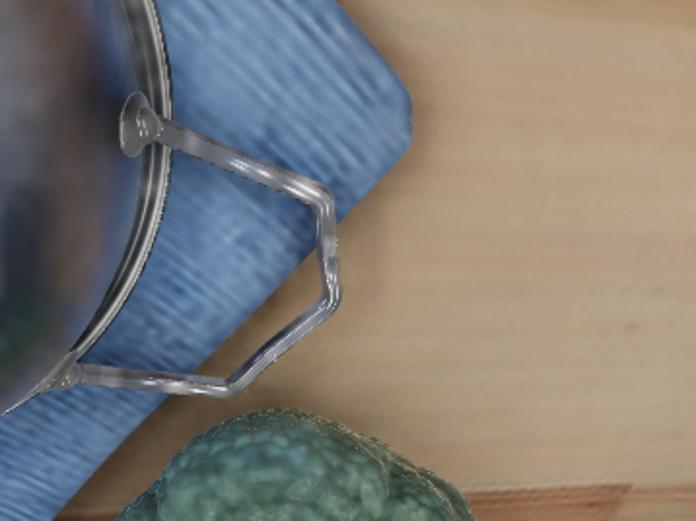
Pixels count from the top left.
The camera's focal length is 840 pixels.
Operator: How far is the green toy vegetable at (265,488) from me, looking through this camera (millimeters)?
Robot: The green toy vegetable at (265,488) appears at a camera distance of 108 mm.
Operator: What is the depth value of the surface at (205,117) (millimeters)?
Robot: In camera coordinates, the surface at (205,117) has a depth of 103 mm.
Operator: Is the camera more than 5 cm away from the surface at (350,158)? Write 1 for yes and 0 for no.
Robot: 1
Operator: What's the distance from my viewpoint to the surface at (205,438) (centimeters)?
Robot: Seen from the camera, the surface at (205,438) lies at a depth of 11 cm.
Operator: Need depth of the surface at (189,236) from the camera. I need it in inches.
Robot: The surface at (189,236) has a depth from the camera of 4 in.
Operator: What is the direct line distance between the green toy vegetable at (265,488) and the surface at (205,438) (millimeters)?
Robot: The straight-line distance between the green toy vegetable at (265,488) and the surface at (205,438) is 12 mm.
